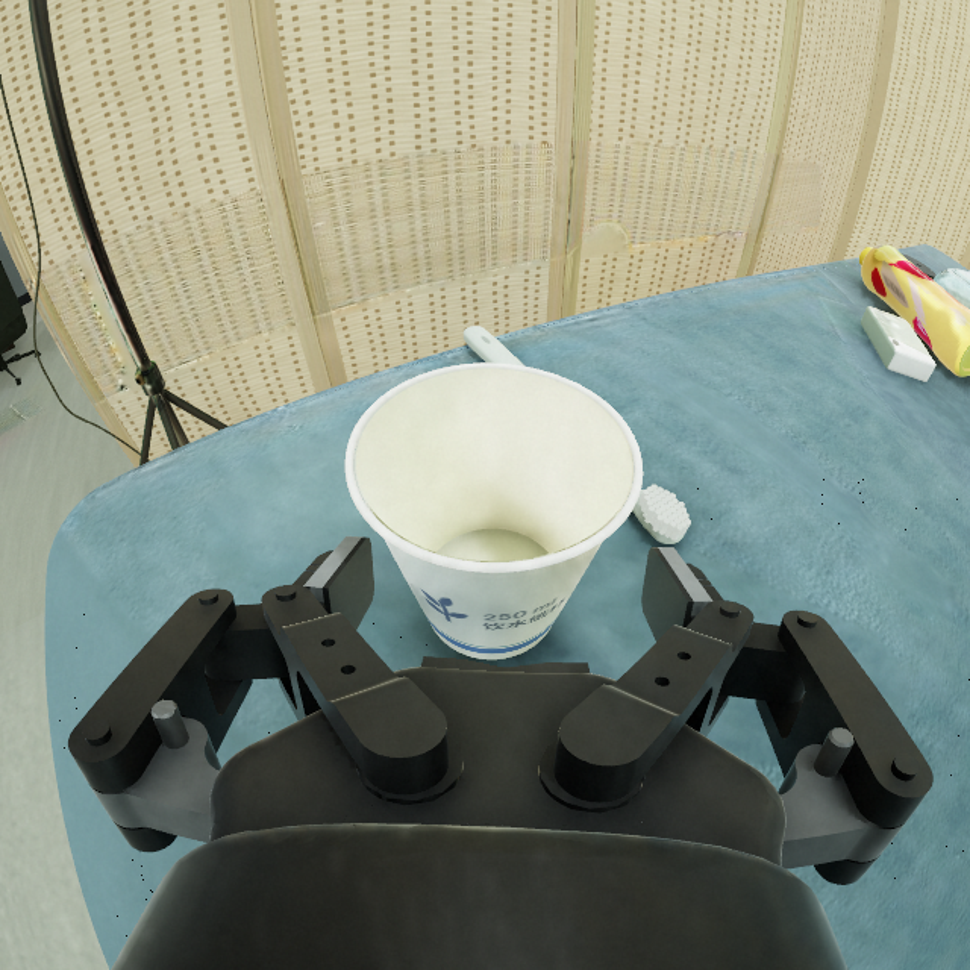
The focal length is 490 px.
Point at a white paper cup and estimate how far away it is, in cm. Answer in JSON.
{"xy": [517, 464], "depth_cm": 17.2}
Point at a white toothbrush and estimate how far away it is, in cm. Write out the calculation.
Pixel: (666, 528)
Opposite edges: (647, 528), (677, 498)
Size in the image = sqrt((677 - 647)**2 + (528 - 498)**2) = 42 px
Real size ~ 1.8 cm
Distance from the camera = focal length * real size / size in the image = 490 * 1.8 / 42 = 21.0 cm
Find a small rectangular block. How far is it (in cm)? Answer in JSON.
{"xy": [907, 344], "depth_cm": 29.5}
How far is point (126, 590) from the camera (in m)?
0.186
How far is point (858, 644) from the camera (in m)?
0.165
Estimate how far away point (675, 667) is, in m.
0.073
